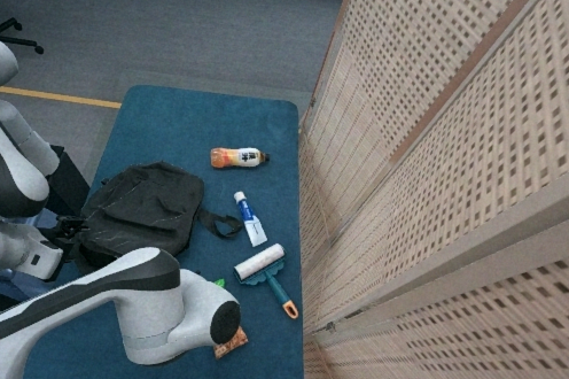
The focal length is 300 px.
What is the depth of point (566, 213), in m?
0.259
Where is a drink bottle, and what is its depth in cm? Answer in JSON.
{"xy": [246, 160], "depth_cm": 105.3}
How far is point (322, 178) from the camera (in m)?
1.214
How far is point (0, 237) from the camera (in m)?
0.514
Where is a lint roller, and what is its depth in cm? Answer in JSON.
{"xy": [279, 252], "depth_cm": 91.4}
